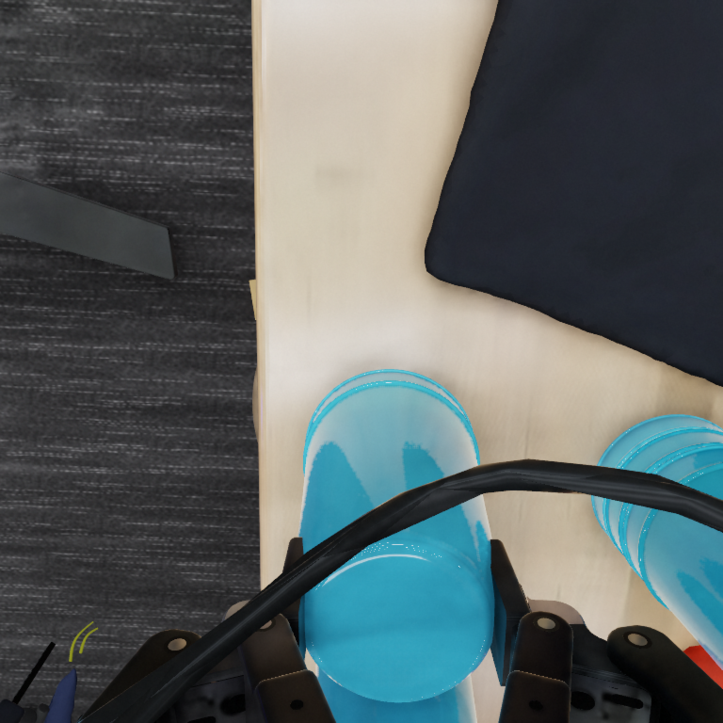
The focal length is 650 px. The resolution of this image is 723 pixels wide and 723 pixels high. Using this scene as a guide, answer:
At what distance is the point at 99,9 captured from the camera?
115.8 cm

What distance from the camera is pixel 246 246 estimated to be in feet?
4.179

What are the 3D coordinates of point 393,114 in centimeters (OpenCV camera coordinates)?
(1.3, -10.1, 26.8)

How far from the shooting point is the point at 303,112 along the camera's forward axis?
10.55 inches

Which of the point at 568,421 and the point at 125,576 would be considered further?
the point at 125,576

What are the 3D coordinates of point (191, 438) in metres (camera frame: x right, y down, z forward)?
(-0.361, 0.163, 1.386)

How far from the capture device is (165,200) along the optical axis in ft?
4.100

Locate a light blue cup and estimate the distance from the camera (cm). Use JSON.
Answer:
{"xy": [641, 429], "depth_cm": 29.8}

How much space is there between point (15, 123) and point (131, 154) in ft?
0.710

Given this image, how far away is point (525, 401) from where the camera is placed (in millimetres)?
300

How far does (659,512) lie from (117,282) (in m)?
1.219

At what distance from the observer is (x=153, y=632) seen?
1.522 metres

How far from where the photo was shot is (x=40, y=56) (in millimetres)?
1178

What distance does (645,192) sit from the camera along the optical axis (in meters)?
0.250

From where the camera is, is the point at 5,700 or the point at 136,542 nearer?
the point at 5,700

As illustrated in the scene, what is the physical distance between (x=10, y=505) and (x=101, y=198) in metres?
0.706

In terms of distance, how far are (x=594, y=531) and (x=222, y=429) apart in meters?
1.141

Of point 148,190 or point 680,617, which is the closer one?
point 680,617
